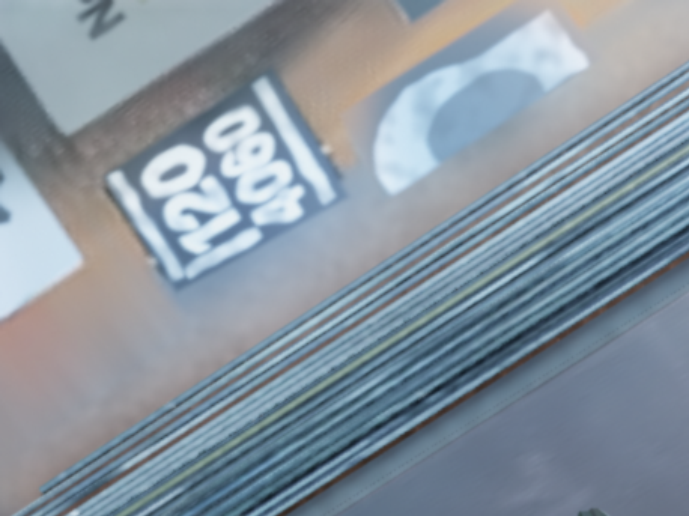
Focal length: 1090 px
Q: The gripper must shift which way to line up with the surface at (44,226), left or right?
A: Left.
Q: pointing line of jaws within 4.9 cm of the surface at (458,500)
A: No.
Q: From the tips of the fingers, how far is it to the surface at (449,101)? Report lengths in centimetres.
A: About 19.5 cm.
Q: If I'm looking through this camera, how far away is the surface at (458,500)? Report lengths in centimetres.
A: About 27.6 cm.
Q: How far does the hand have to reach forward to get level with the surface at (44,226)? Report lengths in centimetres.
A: About 16.3 cm.
